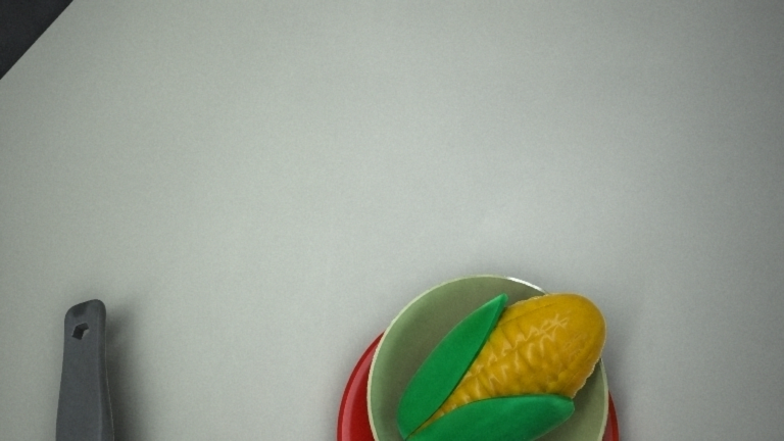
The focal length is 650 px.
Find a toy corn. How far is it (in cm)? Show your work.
Location: (537, 361)
Edges: (419, 366), (593, 366)
Apparent span = 593 - 419 = 174 px
Physical span: about 5.6 cm
Distance from the camera = focal length * physical span / apparent span = 650 * 5.6 / 174 = 20.9 cm
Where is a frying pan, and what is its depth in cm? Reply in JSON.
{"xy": [87, 358], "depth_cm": 26.8}
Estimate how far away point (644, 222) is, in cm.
28.2
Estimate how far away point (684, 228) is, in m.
0.278
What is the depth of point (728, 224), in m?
0.276
